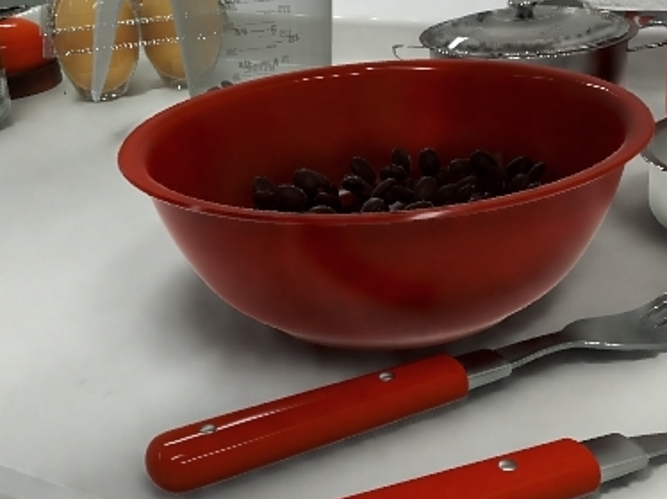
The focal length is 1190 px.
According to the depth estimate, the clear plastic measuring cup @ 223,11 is 531 millimeters from the camera.
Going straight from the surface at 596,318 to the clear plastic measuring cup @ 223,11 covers 252 millimeters.
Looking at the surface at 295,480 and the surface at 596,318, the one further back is the surface at 596,318.
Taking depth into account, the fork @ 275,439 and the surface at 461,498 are 53 millimeters apart.
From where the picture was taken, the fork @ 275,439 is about 293 millimeters away.
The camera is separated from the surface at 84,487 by 296 millimeters.
